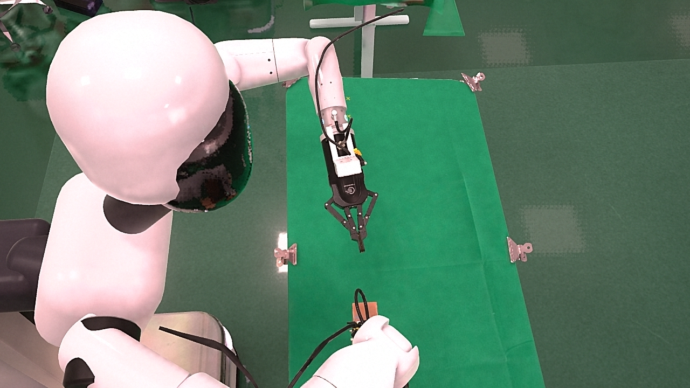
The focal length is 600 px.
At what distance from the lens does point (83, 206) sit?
0.961 metres

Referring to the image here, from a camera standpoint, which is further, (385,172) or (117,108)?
(385,172)

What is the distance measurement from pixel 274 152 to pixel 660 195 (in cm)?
168.1

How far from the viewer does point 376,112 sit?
187.0cm

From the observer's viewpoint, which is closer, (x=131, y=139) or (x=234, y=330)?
(x=131, y=139)

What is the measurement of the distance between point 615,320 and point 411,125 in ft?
3.775

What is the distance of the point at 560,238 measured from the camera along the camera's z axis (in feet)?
8.072

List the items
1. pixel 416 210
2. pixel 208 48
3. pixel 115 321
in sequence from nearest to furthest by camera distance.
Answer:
pixel 208 48, pixel 115 321, pixel 416 210

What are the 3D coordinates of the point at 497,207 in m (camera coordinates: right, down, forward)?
(0.425, 0.037, 1.681)

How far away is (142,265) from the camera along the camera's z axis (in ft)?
3.129

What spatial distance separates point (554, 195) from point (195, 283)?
1.536m

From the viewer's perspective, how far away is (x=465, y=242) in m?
1.621

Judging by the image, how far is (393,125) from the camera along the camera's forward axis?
1.841 metres

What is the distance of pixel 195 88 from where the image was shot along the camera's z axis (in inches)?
23.90

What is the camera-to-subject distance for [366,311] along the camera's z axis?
3.462ft

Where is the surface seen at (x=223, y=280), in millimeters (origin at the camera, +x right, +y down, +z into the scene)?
(-478, 340, 2368)

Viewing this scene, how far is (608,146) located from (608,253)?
1.808ft

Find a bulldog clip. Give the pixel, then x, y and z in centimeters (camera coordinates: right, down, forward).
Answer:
[520, 249], at (46.6, 14.8, 160.0)
